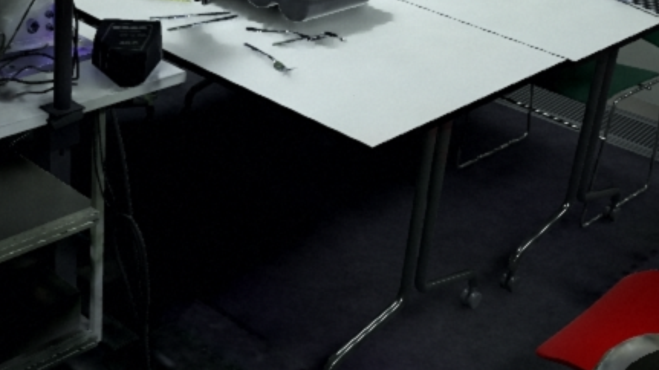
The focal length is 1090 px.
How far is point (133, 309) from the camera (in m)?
2.313
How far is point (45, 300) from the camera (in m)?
2.396
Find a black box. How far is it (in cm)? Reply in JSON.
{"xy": [136, 55], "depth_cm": 220.1}
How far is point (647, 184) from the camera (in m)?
3.629
